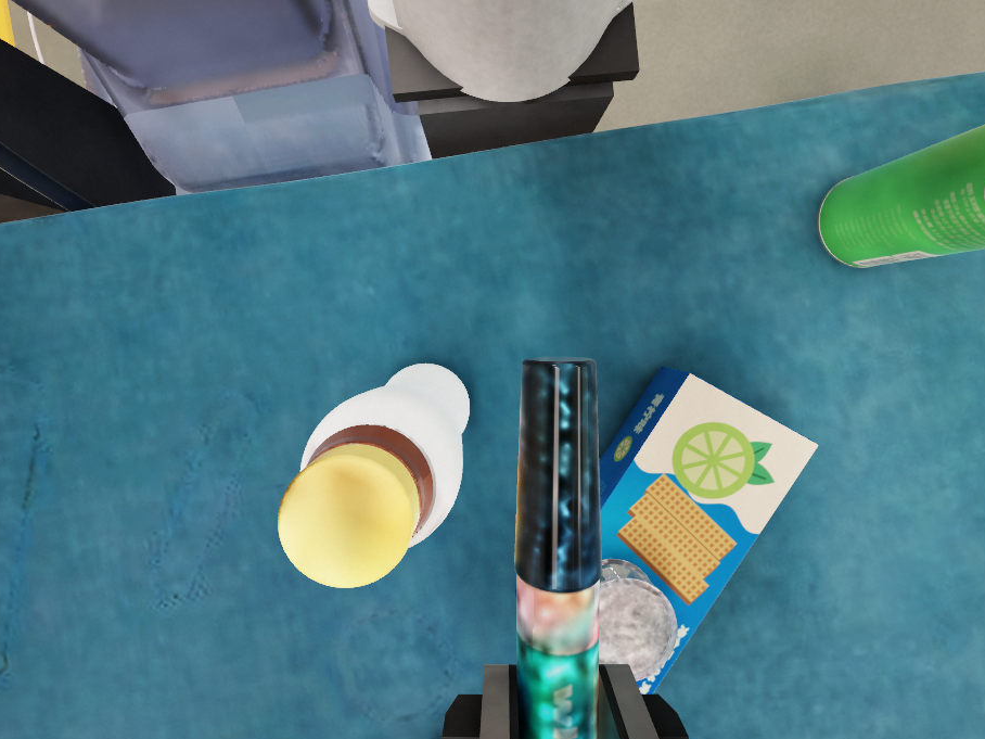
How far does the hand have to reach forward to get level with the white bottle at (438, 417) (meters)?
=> 0.104
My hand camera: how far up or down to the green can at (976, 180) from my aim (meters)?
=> up by 0.150
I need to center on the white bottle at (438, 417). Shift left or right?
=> left
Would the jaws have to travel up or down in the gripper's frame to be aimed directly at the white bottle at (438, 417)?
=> up
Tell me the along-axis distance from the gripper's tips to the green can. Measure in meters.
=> 0.154
